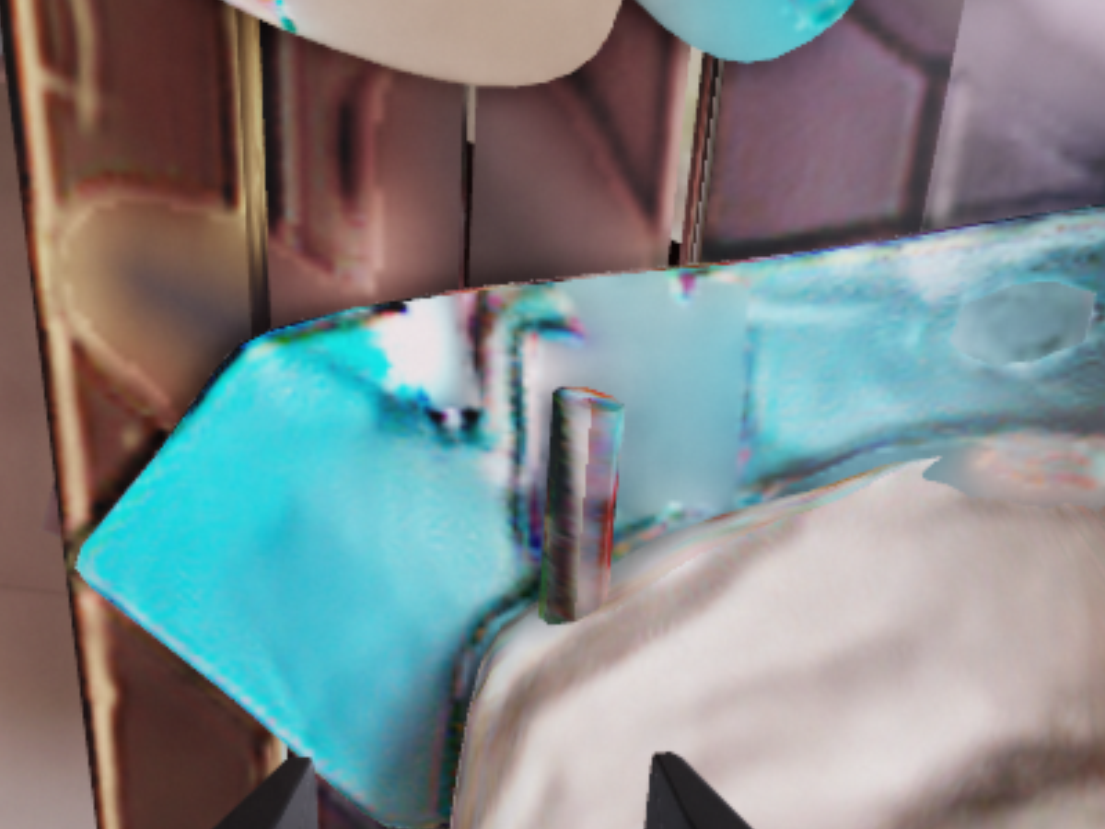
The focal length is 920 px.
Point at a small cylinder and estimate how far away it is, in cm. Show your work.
Location: (584, 473)
Edges: (573, 621), (589, 389)
Size in the image = √((589 − 573)² + (621 − 389)²) = 233 px
Real size ≈ 6.0 cm
Depth = focal length × real size ÷ size in the image = 920 × 6.0 ÷ 233 = 23.7 cm
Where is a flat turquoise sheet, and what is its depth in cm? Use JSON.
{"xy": [291, 462], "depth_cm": 24.3}
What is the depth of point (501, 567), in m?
0.25
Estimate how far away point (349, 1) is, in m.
0.21
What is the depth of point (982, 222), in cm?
22.7
